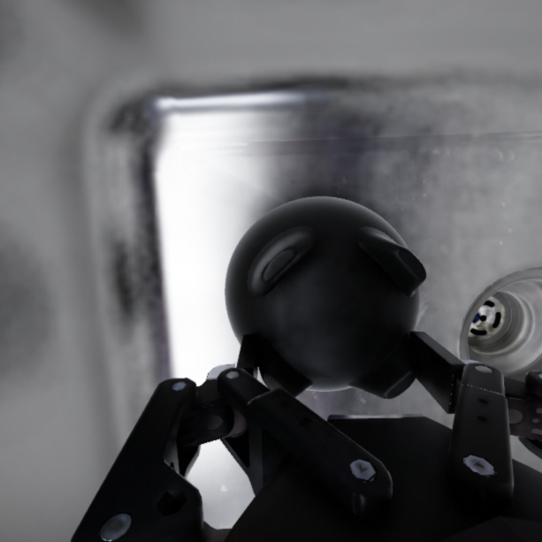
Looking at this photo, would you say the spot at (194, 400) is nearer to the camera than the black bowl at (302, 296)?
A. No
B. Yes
B. Yes
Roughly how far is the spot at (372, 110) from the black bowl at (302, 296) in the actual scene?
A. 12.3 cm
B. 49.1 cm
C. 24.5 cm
A. 12.3 cm
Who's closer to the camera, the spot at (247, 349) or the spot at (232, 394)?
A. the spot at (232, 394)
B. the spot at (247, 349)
A. the spot at (232, 394)
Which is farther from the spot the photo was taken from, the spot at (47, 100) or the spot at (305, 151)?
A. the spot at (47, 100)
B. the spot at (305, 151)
B. the spot at (305, 151)
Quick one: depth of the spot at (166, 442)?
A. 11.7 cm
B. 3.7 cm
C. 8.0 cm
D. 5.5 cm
C. 8.0 cm
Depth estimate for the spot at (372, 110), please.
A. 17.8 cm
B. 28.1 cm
A. 17.8 cm
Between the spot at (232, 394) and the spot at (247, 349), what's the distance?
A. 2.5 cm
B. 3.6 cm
B. 3.6 cm
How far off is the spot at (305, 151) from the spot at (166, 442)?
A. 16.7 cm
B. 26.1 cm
A. 16.7 cm
